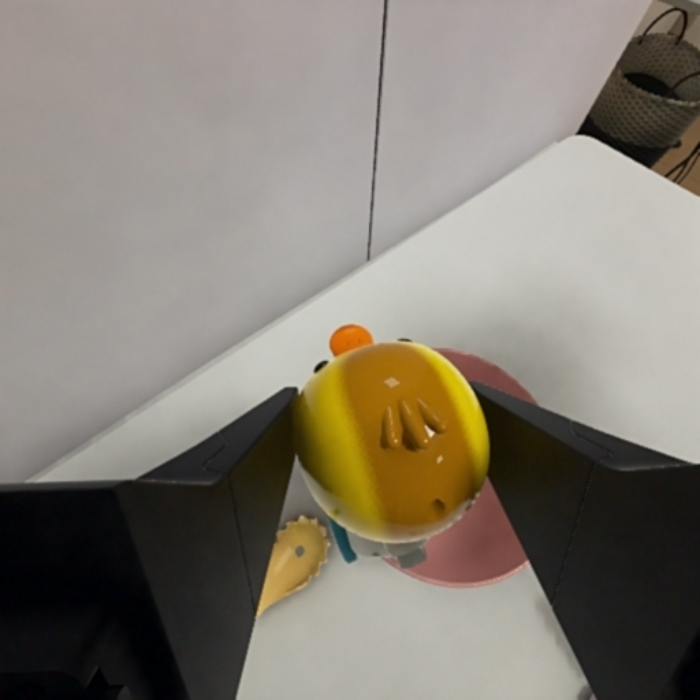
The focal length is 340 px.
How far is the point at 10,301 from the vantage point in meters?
0.178

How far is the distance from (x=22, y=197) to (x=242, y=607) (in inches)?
7.61

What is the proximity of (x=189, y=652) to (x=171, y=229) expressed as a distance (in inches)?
8.49

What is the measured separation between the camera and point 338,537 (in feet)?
0.463

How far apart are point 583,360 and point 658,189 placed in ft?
0.962

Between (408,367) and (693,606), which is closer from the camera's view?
(693,606)

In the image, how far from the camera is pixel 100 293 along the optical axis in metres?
0.207

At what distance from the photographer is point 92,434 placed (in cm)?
29.4

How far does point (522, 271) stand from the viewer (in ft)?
1.227

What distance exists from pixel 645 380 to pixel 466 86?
0.309 metres

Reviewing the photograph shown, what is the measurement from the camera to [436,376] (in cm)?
7.5

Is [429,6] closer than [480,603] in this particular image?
Yes

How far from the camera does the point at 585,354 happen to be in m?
0.329

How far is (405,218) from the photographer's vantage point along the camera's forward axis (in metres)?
0.365

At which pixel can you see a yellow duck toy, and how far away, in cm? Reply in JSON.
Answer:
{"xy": [361, 434], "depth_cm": 6.9}

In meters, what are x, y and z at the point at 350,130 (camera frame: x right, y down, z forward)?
(0.000, -0.154, 0.237)

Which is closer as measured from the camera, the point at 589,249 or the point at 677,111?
the point at 589,249

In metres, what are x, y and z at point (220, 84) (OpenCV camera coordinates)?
(-0.064, -0.132, 0.167)
